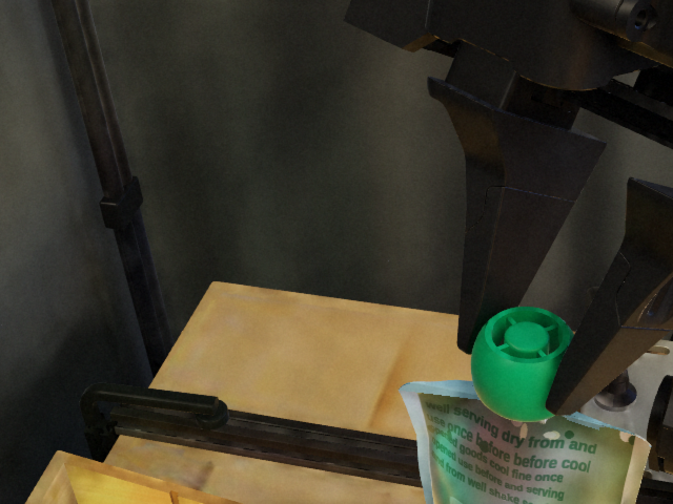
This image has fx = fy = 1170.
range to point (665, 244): 28.4cm
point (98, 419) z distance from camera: 75.8cm
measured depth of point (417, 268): 112.7cm
